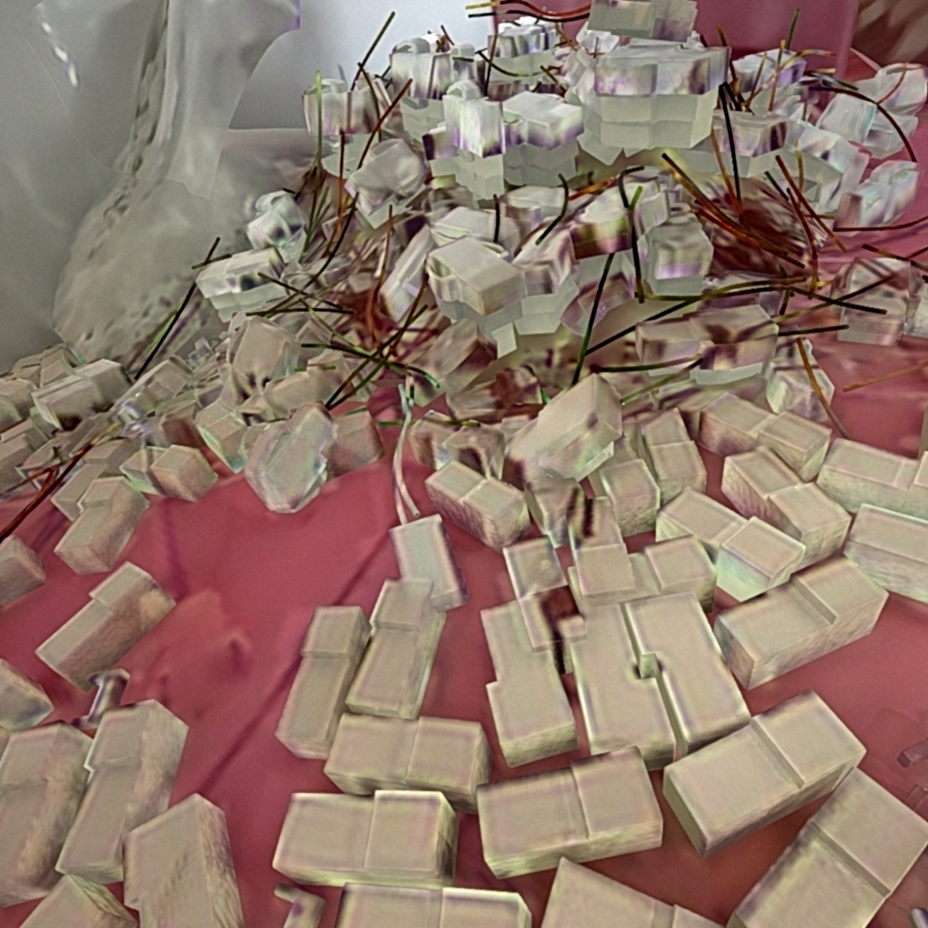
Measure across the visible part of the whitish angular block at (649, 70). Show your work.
Actual size ≈ 3.2 cm
Opposite edges: (594, 73), (728, 68)
Apparent size = √((728 - 594)² + (73 - 68)²) = 134 px
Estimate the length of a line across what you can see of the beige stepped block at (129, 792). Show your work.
Actual size ≈ 1.4 cm
Opposite edges: (87, 781), (168, 803)
Apparent size = √((168 - 87)² + (803 - 781)²) = 84 px
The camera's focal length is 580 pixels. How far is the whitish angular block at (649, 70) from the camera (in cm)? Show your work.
Distance = focal length · actual size / apparent size = 580 · 3.2 / 134 = 13.9 cm
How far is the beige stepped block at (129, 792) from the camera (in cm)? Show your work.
Distance = focal length · actual size / apparent size = 580 · 1.4 / 84 = 9.7 cm
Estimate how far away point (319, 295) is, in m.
0.22
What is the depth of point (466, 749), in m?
0.09
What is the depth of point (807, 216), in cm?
18.2
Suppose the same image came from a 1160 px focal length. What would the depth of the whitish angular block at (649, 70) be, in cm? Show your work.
Distance = focal length · actual size / apparent size = 1160 · 3.2 / 134 = 27.7 cm
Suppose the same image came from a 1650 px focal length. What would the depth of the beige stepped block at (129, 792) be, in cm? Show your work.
Distance = focal length · actual size / apparent size = 1650 · 1.4 / 84 = 27.5 cm
